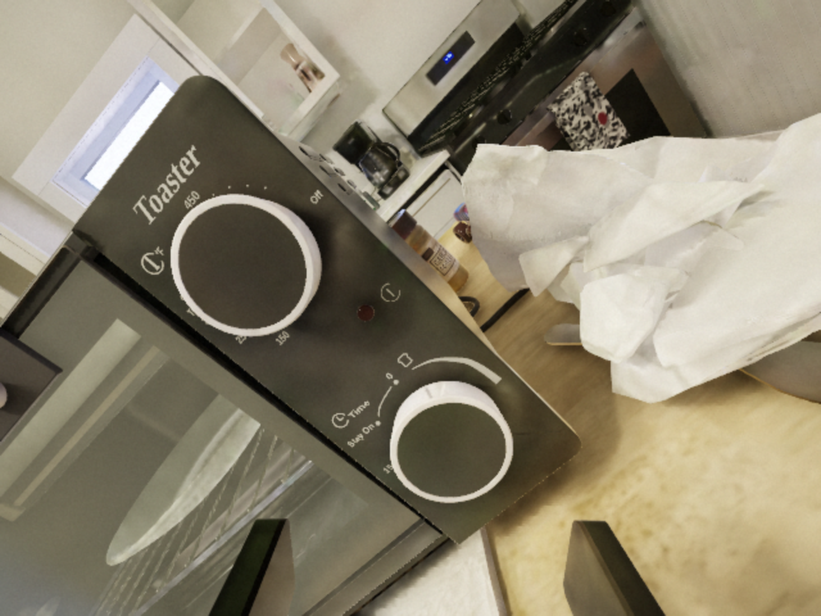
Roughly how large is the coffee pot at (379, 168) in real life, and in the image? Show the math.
Physical size ≈ 18.3 cm
Edge pixels: (366, 176), (396, 147)
Apparent size = √((396 − 366)² + (176 − 147)²) = 42 px
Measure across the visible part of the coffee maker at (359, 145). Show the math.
Physical size ≈ 18.7 cm
Edge pixels: (347, 161), (372, 129)
Apparent size = √((372 − 347)² + (161 − 129)²) = 41 px
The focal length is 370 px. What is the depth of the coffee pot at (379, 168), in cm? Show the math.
Depth = focal length × physical size / apparent size = 370 × 18.3 / 42 = 161.2 cm
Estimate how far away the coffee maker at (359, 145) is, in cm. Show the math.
Depth = focal length × physical size / apparent size = 370 × 18.7 / 41 = 168.8 cm
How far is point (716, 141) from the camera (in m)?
0.20
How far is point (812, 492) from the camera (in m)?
0.11
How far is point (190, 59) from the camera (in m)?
1.42
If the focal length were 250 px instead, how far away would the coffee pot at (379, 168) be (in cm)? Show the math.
Depth = focal length × physical size / apparent size = 250 × 18.3 / 42 = 108.9 cm
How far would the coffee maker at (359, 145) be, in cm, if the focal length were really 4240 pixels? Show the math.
Depth = focal length × physical size / apparent size = 4240 × 18.7 / 41 = 1933.9 cm
